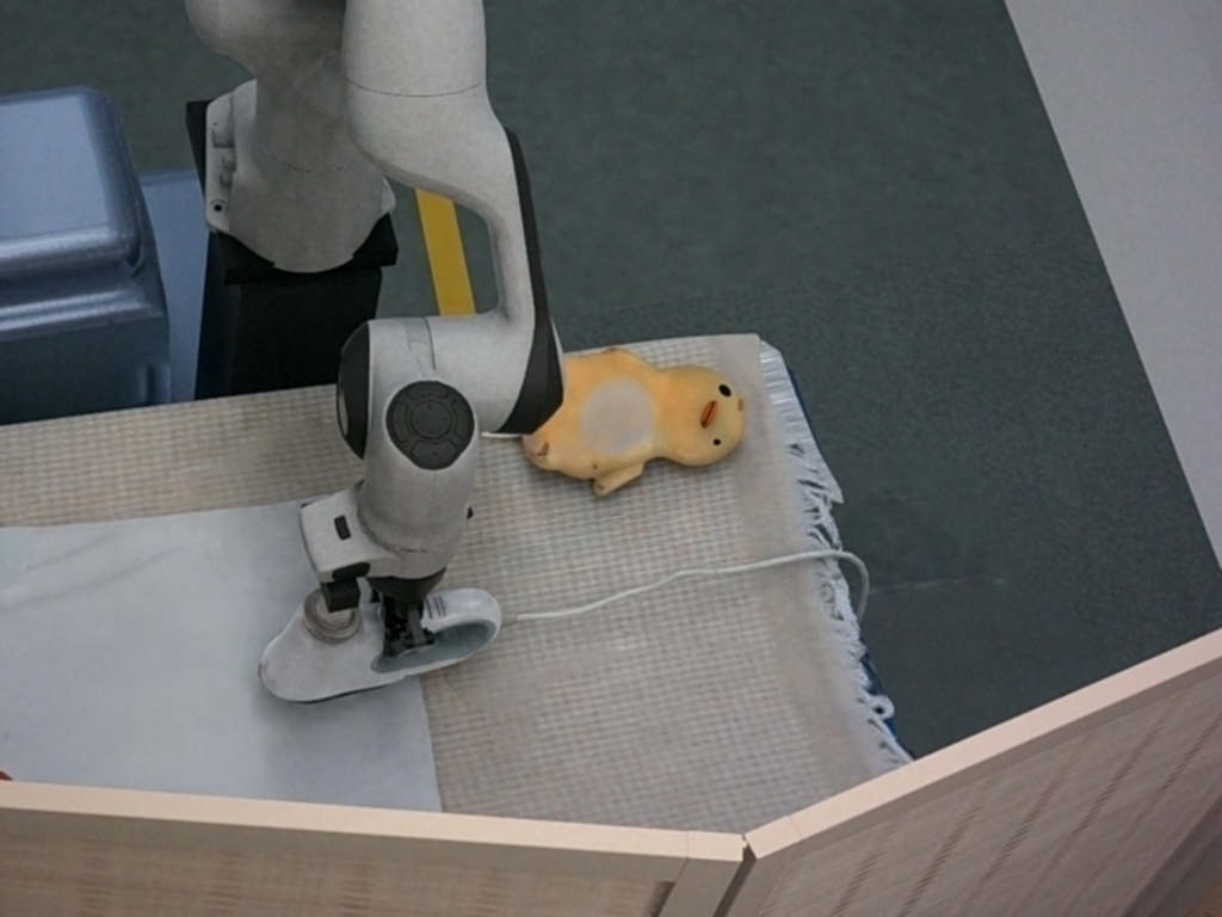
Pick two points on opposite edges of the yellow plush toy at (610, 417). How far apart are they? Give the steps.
Real size ≈ 20.9 cm
Edges: (524, 444), (729, 381)
Apparent size = √((729 − 524)² + (444 − 381)²) = 214 px
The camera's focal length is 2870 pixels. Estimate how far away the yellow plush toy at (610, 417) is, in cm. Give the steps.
Distance = focal length × real size ÷ apparent size = 2870 × 20.9 ÷ 214 = 280.3 cm
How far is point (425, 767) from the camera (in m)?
2.538
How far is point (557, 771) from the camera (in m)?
2.561
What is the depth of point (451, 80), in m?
2.152
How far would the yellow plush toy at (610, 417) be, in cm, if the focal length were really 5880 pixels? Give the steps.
Distance = focal length × real size ÷ apparent size = 5880 × 20.9 ÷ 214 = 574.3 cm
